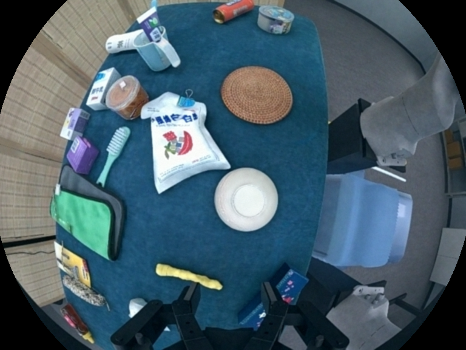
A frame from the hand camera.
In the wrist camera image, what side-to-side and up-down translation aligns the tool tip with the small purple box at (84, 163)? 34.1 centimetres to the left / 15.8 centimetres up
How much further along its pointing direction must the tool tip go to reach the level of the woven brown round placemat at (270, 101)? Approx. 14.6 centimetres
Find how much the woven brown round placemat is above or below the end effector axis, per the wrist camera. 29.1 centimetres up
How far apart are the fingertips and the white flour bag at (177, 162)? Approx. 21.2 centimetres
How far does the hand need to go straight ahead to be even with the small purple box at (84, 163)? Approx. 11.7 centimetres
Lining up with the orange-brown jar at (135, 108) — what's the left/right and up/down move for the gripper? 20.4 centimetres to the left / 27.3 centimetres up
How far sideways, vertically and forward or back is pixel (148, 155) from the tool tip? 17.2 centimetres to the left / 17.7 centimetres up / 15.1 centimetres forward
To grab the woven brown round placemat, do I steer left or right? Right
